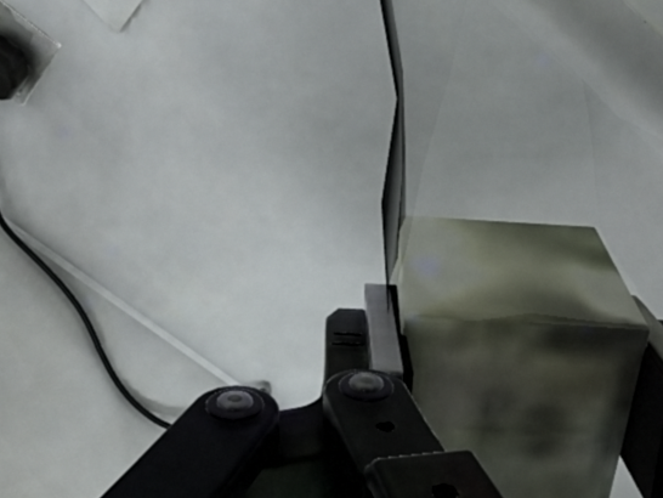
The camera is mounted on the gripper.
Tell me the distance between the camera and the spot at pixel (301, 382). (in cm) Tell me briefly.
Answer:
Approximately 88.5 cm.
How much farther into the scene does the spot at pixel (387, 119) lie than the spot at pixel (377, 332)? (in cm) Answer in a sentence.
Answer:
The spot at pixel (387, 119) is 48.5 cm farther back.
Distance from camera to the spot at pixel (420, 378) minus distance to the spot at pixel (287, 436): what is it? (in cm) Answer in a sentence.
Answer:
It's 2.6 cm deeper.
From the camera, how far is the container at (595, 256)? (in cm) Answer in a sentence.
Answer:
Its depth is about 13.1 cm.
